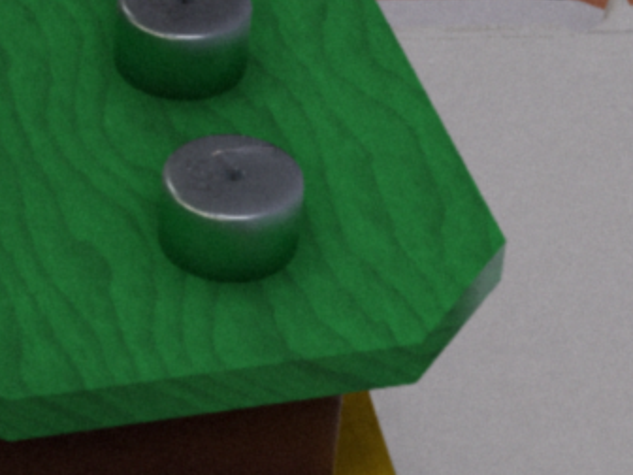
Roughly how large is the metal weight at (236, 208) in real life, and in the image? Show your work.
Real size ~ 2.4 cm
Edges: (160, 203), (301, 213)
Apparent size = sqrt((301 - 160)**2 + (213 - 203)**2) = 141 px
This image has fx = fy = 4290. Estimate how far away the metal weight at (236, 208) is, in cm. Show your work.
Distance = focal length * real size / apparent size = 4290 * 2.4 / 141 = 73.0 cm
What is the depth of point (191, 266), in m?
0.740
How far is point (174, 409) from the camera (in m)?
0.724
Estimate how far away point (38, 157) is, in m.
0.764
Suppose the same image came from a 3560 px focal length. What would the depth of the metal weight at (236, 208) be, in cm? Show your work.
Distance = focal length * real size / apparent size = 3560 * 2.4 / 141 = 60.6 cm
